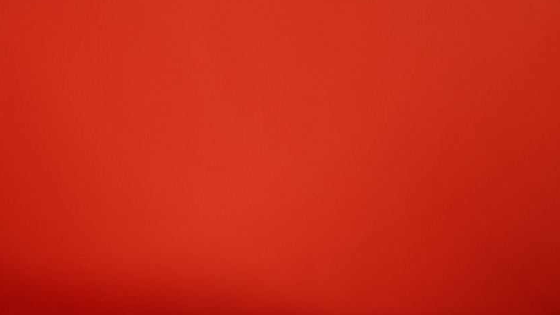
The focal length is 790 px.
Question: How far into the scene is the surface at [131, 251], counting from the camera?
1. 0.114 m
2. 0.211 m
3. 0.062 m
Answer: 1

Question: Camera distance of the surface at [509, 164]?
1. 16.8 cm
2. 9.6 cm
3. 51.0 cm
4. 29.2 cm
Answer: 2

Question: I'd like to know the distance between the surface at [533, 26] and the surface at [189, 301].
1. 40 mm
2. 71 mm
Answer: 2

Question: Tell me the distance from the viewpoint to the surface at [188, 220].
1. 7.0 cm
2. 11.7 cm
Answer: 2

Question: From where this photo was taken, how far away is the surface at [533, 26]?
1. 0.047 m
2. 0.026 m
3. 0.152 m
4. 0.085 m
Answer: 4

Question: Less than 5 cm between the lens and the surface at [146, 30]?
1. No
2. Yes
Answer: 1

